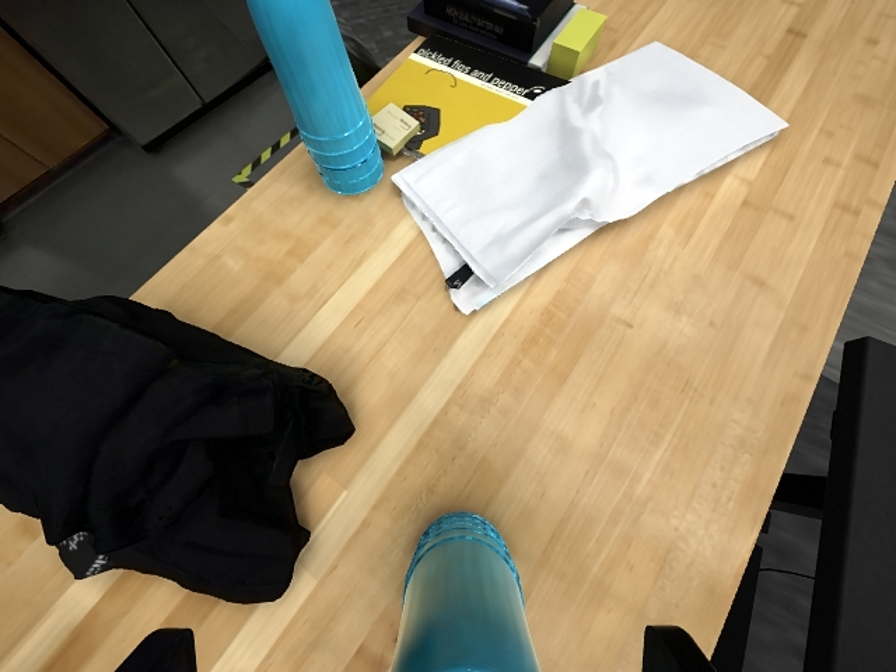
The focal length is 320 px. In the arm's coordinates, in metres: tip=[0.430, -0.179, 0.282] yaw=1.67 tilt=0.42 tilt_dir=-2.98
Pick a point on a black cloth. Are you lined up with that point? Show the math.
Black cloth: pixel (125, 440)
Where the gripper would land: (448, 487)
Error right in the picture ≈ -0.177 m
Error up in the picture ≈ 0.038 m
Picture right, in the arm's axes = (cos(yaw), sin(yaw)) = (cos(1.67), sin(1.67)) = (-0.099, 0.995)
Picture up, in the arm's axes = (-sin(yaw), cos(yaw)) = (-0.995, -0.099)
Move = error right * picture right + error up * picture up = -0.177 * (-0.099, 0.995) + 0.038 * (-0.995, -0.099) = (-0.020, -0.180) m
New position = tip + move = (0.430, -0.179) + (-0.020, -0.180) = (0.410, -0.359) m
Length of the move = sqrt((-0.020)^2 + (-0.180)^2) = 0.181 m
Lined up (within 0.02 m)? 0.181 >= 0.02, so no
